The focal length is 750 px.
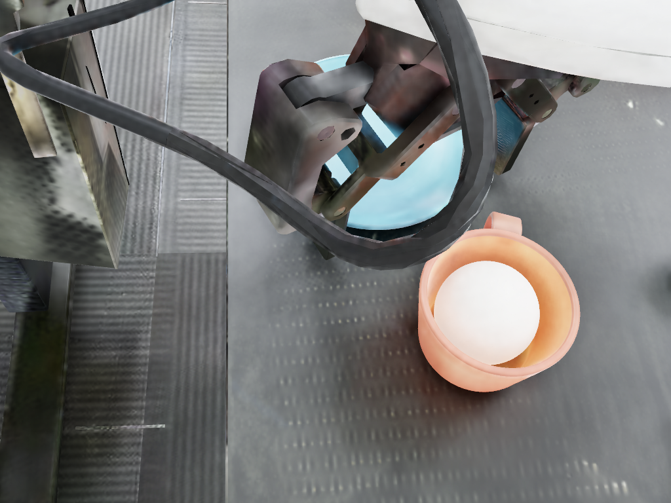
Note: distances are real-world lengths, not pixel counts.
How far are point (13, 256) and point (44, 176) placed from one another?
0.190 meters

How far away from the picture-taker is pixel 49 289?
1.013m

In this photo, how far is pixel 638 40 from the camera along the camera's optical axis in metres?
0.129

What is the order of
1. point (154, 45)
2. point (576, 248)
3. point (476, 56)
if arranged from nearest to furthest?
1. point (476, 56)
2. point (576, 248)
3. point (154, 45)

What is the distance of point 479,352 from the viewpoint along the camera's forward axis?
0.275 m

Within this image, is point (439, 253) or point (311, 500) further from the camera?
point (311, 500)

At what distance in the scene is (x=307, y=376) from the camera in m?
0.295

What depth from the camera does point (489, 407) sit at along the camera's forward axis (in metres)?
0.296

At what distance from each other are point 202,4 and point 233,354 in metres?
1.252

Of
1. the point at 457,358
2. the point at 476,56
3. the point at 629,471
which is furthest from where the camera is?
the point at 629,471

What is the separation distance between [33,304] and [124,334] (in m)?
0.147

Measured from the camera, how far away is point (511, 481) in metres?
0.282

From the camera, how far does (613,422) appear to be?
0.977ft

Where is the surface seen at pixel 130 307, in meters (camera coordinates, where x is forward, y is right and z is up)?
(1.107, -0.302, -0.082)

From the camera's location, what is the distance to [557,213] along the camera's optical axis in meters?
0.345

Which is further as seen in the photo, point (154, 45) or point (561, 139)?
point (154, 45)

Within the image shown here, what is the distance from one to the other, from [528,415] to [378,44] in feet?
0.518

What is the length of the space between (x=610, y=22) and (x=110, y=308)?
1.054m

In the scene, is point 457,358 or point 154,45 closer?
point 457,358

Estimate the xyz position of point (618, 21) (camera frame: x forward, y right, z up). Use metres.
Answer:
(0.127, 0.048, 0.039)

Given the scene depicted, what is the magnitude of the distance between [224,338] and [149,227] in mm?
224

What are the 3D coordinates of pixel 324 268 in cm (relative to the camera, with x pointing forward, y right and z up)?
(31.9, -0.5, -0.7)

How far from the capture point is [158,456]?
1006mm
